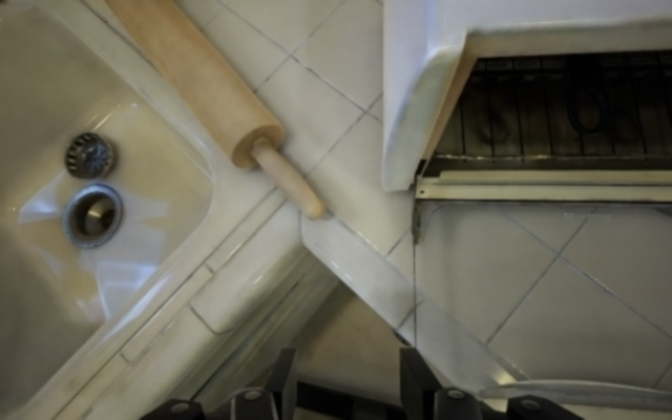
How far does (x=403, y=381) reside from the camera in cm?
12.7

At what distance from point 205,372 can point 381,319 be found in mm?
814

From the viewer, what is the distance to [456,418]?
0.08 meters

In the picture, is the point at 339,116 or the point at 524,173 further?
the point at 339,116

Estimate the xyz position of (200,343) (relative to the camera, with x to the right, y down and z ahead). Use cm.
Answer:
(-12.8, 12.6, 30.0)

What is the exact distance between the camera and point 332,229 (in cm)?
30.8

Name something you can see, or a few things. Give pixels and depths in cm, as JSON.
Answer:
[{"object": "wooden rolling pin", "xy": [252, 147], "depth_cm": 29.7}, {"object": "oven rack", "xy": [590, 155], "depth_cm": 22.5}, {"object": "sink strainer", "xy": [76, 149], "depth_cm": 58.4}]

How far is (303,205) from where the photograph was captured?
279 mm

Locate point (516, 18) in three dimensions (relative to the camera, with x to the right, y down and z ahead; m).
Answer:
(0.062, -0.066, 0.110)

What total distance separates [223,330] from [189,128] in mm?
216

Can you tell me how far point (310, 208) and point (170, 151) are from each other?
0.41 metres

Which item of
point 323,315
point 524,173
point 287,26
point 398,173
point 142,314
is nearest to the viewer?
point 398,173

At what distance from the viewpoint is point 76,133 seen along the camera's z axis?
1.914ft

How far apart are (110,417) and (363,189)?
0.32 m

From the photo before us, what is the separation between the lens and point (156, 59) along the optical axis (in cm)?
31.7

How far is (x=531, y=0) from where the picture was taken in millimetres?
111

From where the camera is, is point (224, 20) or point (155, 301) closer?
point (155, 301)

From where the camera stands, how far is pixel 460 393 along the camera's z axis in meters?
0.09
